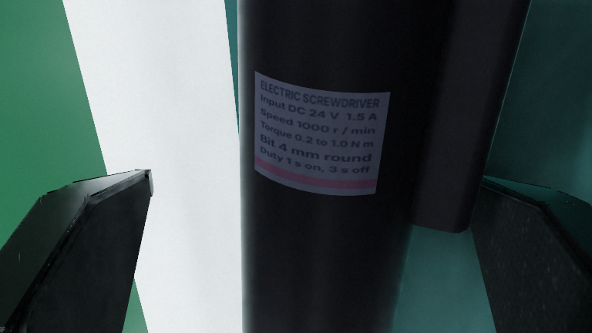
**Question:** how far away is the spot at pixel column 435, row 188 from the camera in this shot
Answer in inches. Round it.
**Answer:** 3in

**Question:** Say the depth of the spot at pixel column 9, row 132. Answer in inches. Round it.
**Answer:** 6in

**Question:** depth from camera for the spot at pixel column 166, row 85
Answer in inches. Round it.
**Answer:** 5in

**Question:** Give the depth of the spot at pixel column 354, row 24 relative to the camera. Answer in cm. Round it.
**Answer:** 7cm

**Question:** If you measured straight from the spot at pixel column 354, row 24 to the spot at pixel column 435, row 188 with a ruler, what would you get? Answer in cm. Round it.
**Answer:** 3cm

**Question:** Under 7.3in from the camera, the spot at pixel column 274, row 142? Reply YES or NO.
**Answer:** YES

